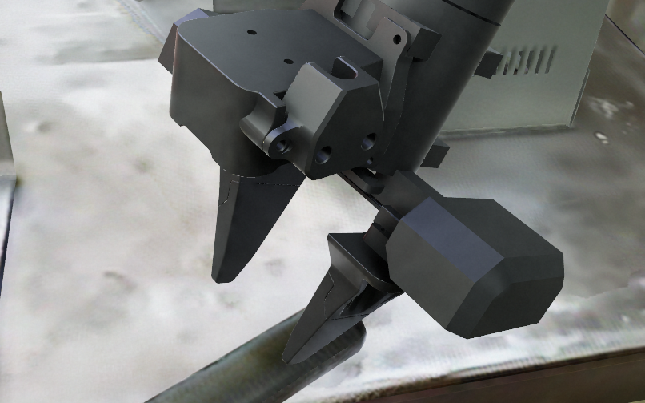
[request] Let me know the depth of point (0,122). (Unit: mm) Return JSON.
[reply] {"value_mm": 437}
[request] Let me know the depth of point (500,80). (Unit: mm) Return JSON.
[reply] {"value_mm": 493}
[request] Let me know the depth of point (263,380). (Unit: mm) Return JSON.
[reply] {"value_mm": 348}
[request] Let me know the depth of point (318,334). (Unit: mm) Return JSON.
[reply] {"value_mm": 310}
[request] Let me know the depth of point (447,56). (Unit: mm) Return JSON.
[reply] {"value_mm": 270}
